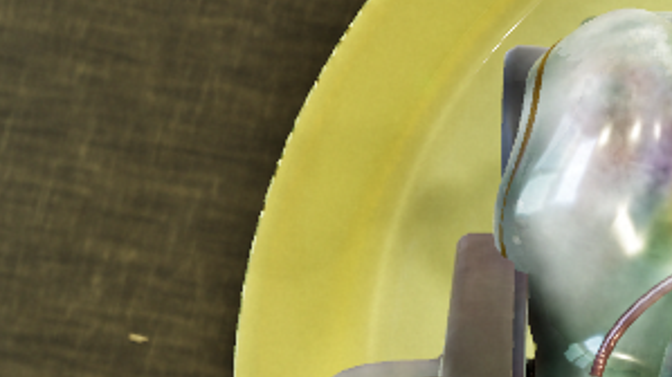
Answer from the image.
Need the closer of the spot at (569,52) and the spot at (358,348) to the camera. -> The spot at (569,52)
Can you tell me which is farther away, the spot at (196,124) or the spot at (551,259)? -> The spot at (196,124)
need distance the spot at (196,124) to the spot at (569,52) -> Approximately 8.1 cm
